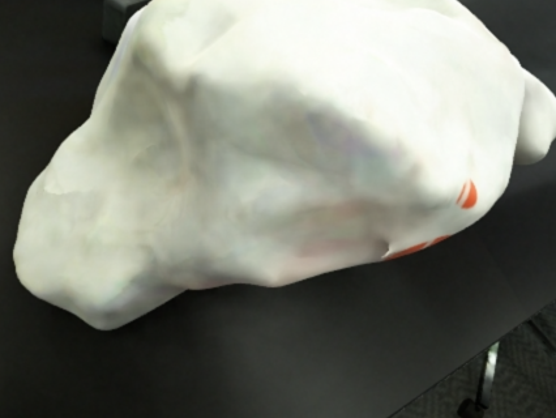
> Which one is less deep in the scene, the spot at pixel 540,267 or the spot at pixel 52,199?
a. the spot at pixel 52,199
b. the spot at pixel 540,267
a
> Which is at less depth: the spot at pixel 206,224 or the spot at pixel 376,146?
a. the spot at pixel 206,224
b. the spot at pixel 376,146
b
> Depth of the spot at pixel 197,244 from the viewer?
a. 0.333m
b. 0.174m
b
> Verify: the spot at pixel 398,264 has smaller depth from the camera than the spot at pixel 197,250.
a. No
b. Yes
a
> How far is the spot at pixel 376,146 located from the spot at pixel 52,199?
a. 0.319m
b. 0.180m
c. 0.101m
b
> Based on this photo, what's the distance between the spot at pixel 540,267 and the spot at pixel 197,250?
a. 0.390m
b. 0.944m
c. 0.607m
d. 0.251m
a
> Report the point-to-point distance between the spot at pixel 398,264 and the spot at pixel 206,224.
a. 0.238m
b. 0.083m
c. 0.141m
d. 0.401m
a
